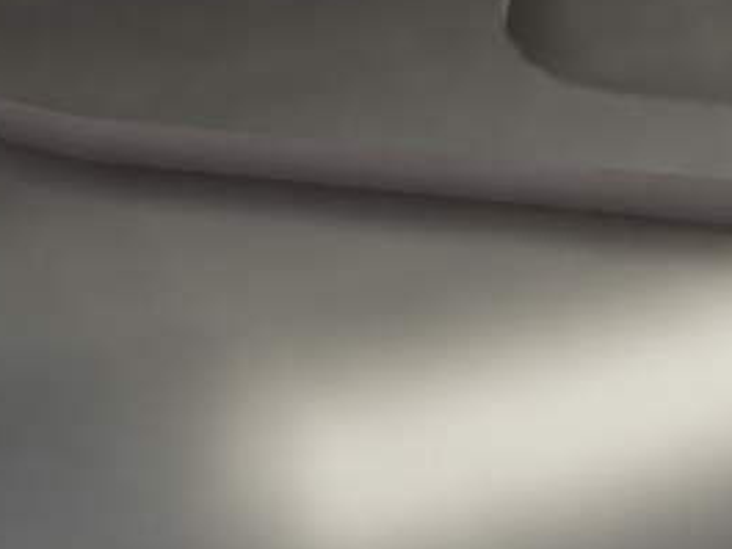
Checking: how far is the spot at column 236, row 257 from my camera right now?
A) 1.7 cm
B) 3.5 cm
B
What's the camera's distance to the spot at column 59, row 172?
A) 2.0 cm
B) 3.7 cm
B
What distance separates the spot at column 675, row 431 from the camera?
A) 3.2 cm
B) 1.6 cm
A
